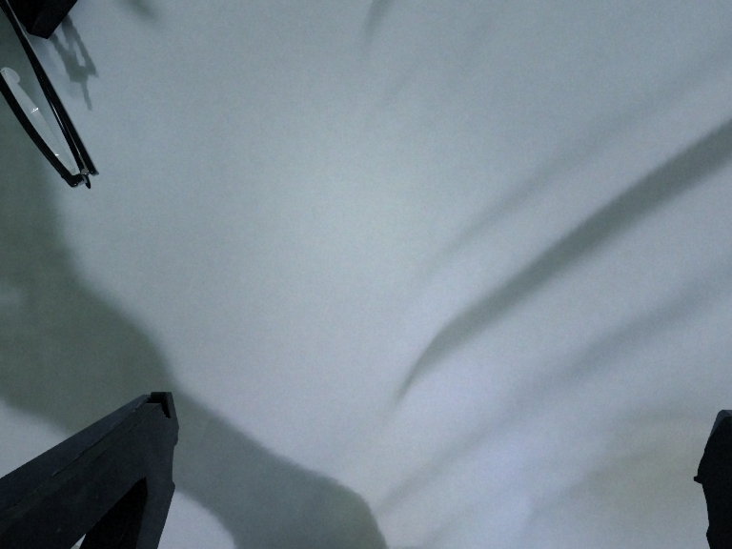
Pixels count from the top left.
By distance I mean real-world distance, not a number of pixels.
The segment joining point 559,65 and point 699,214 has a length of 112 mm.
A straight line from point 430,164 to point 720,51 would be 163 mm long.
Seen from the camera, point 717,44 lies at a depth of 299 mm.
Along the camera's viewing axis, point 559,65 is 312 mm out.
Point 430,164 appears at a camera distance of 338 mm.
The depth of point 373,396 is 371 mm.
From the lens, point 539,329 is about 341 mm away.
